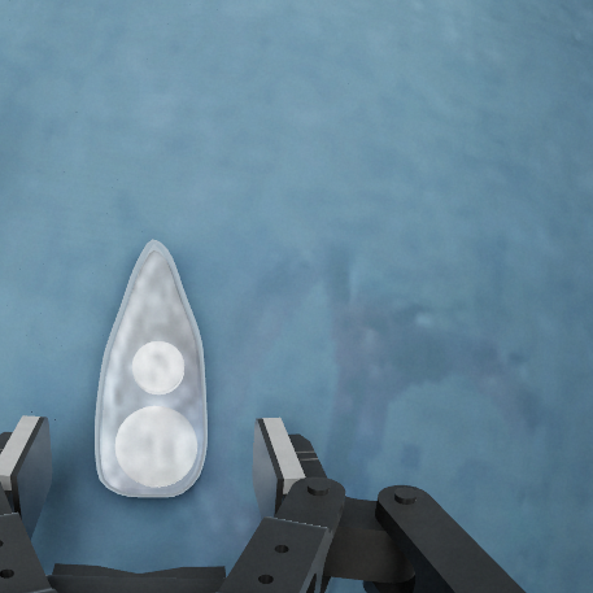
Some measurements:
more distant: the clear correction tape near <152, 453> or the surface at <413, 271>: surface at <413, 271>
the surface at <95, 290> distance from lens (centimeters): 20.7
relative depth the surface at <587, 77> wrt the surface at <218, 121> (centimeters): 5.1
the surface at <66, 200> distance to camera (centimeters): 21.6
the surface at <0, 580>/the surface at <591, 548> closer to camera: surface at <0, 580>
